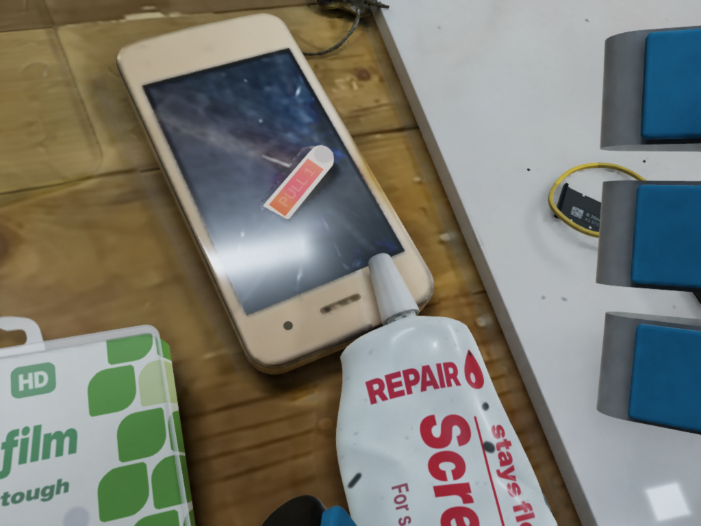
Find the distance between the yellow rubber band located at <606, 166> and the surface at <395, 308>. In centimetres, please. A rough figure will do. Number only. Answer: 12
Estimate the distance from the camera to the yellow rubber band located at <606, 166>. In centimetres, please. A rough figure will do. Number only. Answer: 24
From the surface at <217, 201>, how far is the surface at <224, 415> in centimetres? A rough figure will do. Number only. Answer: 7
what is distance of the surface at <217, 201> to the camera
In centimetres, please. A rough figure will do. Number only. Answer: 20
Is it more than 28 centimeters from the camera to the surface at <611, 195>? Answer: Nope
depth from camera for the surface at <554, 290>
In centimetres, please. A rough figure will do. Number only. Answer: 21
Measure the surface at <554, 290> to the surface at <286, 487>, straight line. In centimetres, please. A rough figure will do. Number only. Answer: 11
